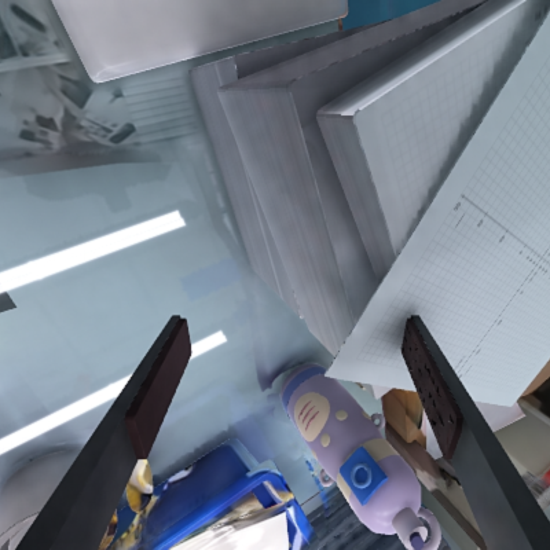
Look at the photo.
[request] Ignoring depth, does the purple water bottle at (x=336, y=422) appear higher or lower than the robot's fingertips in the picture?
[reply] lower
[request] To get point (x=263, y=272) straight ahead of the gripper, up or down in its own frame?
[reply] down
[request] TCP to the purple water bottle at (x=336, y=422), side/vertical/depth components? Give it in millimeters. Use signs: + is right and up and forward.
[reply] [+38, -196, +120]
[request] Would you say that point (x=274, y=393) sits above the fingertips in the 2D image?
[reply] no
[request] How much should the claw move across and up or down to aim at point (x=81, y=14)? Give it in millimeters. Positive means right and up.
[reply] [-131, +141]
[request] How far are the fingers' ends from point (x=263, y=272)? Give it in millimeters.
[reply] 160
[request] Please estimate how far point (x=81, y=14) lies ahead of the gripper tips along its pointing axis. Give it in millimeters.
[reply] 133
